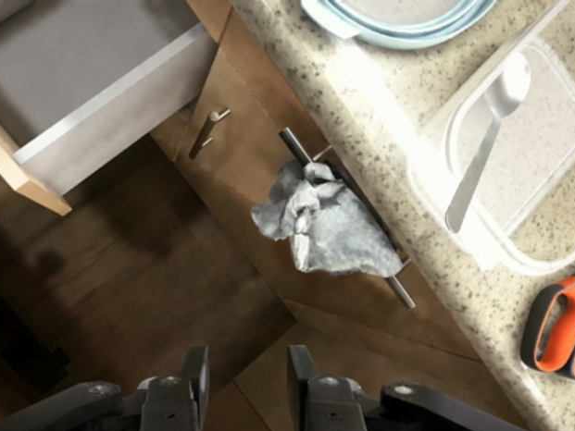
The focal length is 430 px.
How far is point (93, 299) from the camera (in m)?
1.084
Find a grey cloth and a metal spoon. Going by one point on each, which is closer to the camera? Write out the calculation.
Grey cloth: pixel (330, 241), depth ≈ 39.1 cm
Metal spoon: pixel (511, 98), depth ≈ 32.2 cm
Depths: 32.2 < 39.1
Closer: metal spoon
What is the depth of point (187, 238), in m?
1.133
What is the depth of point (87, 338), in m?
1.085
